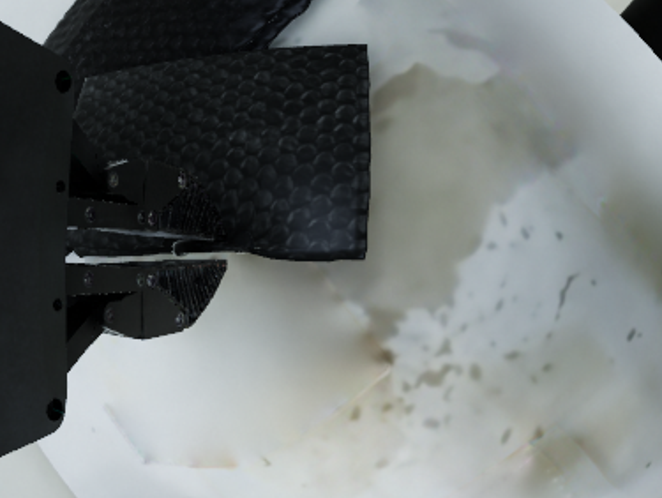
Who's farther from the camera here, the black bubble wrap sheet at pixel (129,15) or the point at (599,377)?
the black bubble wrap sheet at pixel (129,15)
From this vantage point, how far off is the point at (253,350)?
roughly 0.238 m
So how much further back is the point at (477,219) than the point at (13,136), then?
roughly 0.161 m
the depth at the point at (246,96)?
roughly 0.213 m
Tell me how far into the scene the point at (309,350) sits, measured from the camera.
roughly 0.233 m
